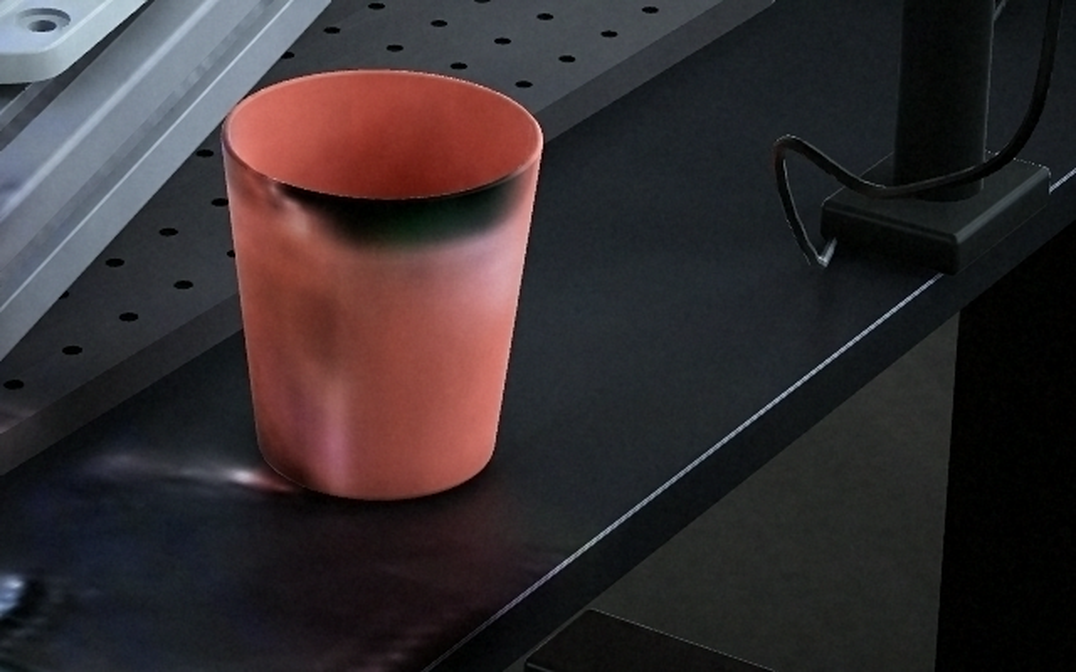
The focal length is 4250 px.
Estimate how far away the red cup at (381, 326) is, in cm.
117.6
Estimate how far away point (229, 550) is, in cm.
112.2
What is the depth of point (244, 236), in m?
1.121
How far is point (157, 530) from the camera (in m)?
1.131
